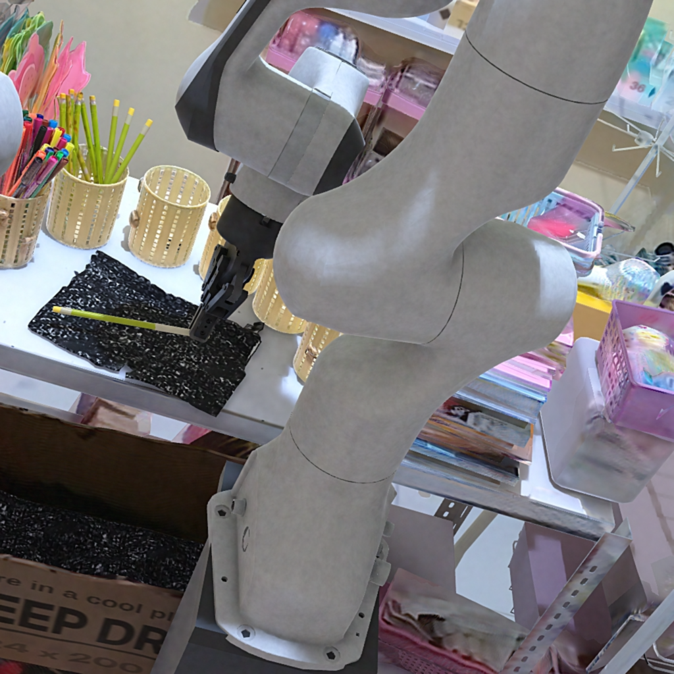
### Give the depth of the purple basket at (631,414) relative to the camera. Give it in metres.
1.127 m

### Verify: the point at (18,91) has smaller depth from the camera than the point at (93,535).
yep

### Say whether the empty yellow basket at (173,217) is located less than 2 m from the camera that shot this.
yep

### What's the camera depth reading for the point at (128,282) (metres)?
1.234 m

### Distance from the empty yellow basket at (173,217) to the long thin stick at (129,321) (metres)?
0.160 m

